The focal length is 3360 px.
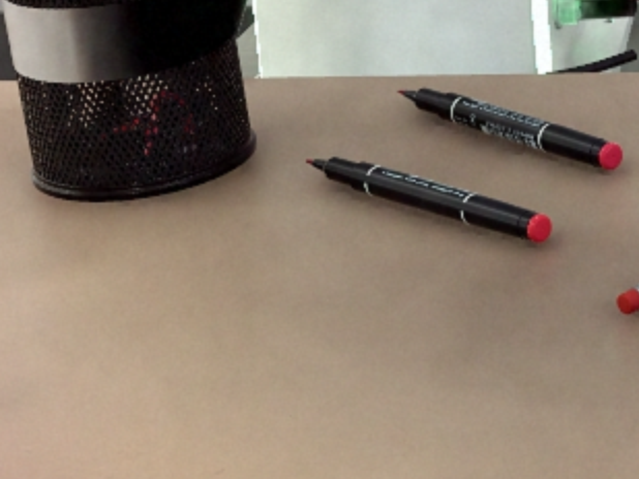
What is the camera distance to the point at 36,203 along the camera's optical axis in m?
1.20

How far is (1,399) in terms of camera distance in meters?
1.03

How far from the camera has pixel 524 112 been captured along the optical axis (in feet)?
3.97

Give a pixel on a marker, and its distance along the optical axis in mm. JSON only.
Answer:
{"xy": [389, 184], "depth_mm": 1134}

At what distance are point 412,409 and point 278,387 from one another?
1.98 inches

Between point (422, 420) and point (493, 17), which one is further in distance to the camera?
point (493, 17)

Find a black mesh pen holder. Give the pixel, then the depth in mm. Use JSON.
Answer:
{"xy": [118, 36], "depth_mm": 1162}

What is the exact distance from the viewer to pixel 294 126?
48.54 inches

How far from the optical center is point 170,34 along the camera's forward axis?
116.8cm

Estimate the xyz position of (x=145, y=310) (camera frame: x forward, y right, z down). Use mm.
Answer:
(1081, -56, 23)

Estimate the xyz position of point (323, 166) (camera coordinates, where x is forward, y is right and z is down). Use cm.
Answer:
(116.6, 0.1, -2.5)

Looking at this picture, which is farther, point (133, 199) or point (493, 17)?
point (493, 17)

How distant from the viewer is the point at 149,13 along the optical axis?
1.16 meters

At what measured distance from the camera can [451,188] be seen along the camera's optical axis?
43.85 inches

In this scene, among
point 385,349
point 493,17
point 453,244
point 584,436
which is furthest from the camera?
point 493,17

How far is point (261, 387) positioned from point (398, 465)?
0.08 meters

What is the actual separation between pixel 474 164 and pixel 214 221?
0.306 ft

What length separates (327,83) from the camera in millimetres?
1276

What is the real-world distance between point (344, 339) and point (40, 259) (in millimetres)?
150
